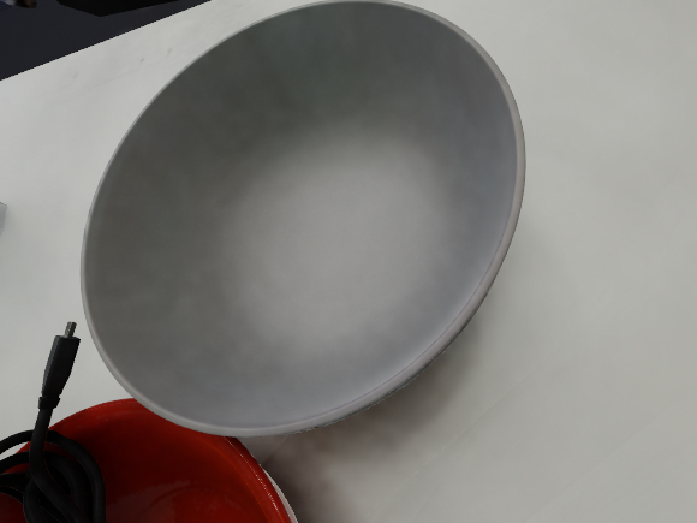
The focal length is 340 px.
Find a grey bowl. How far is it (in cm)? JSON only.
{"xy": [258, 237], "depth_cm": 18.9}
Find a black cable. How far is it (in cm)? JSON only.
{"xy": [39, 487], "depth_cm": 12.1}
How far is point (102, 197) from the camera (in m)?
0.147
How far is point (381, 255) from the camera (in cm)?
16.5
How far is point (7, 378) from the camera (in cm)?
21.9
